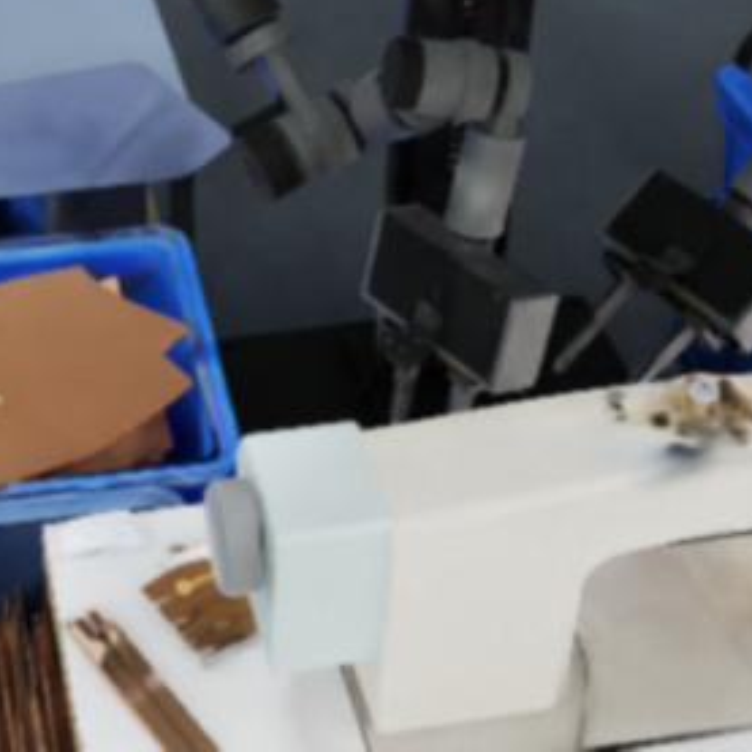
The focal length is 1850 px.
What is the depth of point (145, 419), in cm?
168.7
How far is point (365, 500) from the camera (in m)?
1.209
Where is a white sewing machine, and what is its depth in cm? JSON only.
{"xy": [454, 661], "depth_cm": 127.6}
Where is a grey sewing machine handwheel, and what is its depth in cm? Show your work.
Location: (232, 500)
Opposite edges: (227, 478), (243, 594)
Size in the image = √((243 − 227)² + (594 − 478)²) = 117 px
Physical size ≈ 7.6 cm
Depth = focal length × physical size / size in the image = 1850 × 7.6 / 117 = 120.2 cm
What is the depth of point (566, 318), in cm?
238.5
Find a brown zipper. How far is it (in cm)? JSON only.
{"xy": [223, 623], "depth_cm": 137.3}
